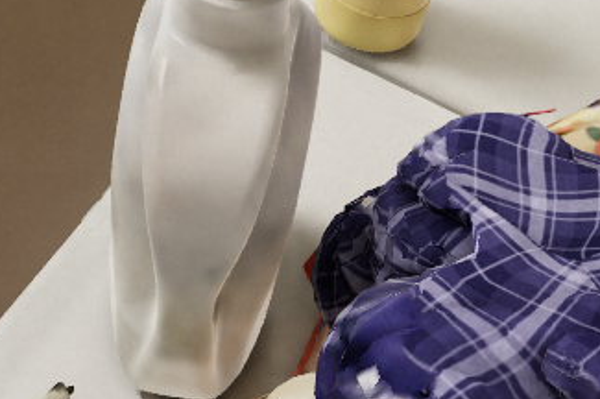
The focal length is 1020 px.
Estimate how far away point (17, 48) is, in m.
2.304
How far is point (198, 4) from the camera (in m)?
0.463
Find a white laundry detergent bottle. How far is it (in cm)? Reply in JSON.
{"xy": [202, 305], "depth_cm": 50.4}
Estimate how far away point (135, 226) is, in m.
0.543
